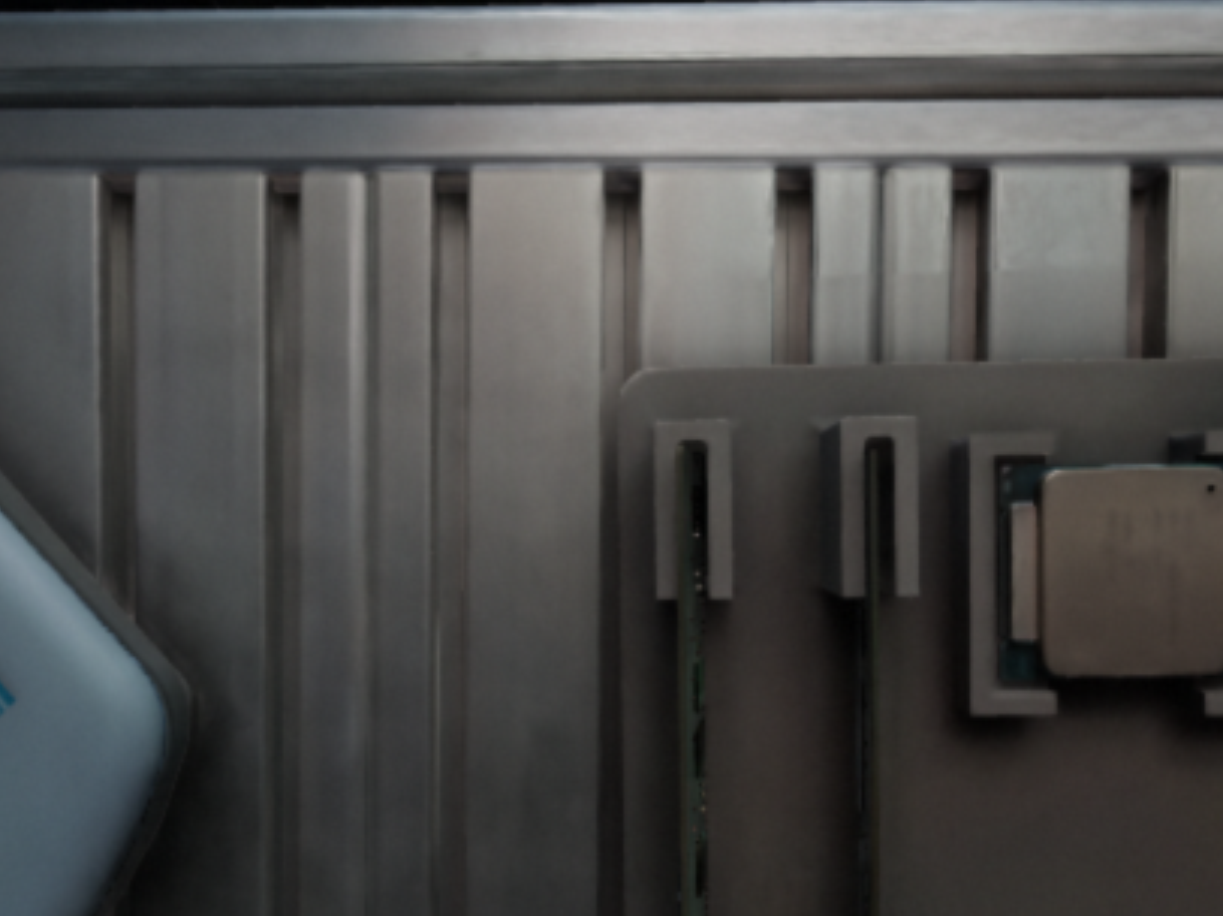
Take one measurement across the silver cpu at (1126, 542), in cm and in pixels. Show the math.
True size: about 4.3 cm
Endpoints: (1125, 464), (1128, 677)
Size in pixels = sqrt((1128 - 1125)^2 + (677 - 464)^2) = 213 px
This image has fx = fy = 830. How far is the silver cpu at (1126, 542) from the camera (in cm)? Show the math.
Distance from the camera = focal length * true size / size in pixels = 830 * 4.3 / 213 = 16.8 cm
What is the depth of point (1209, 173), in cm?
18.7
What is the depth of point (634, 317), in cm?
20.4
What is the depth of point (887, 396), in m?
0.183
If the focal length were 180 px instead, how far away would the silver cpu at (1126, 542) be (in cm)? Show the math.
Distance from the camera = focal length * true size / size in pixels = 180 * 4.3 / 213 = 3.6 cm
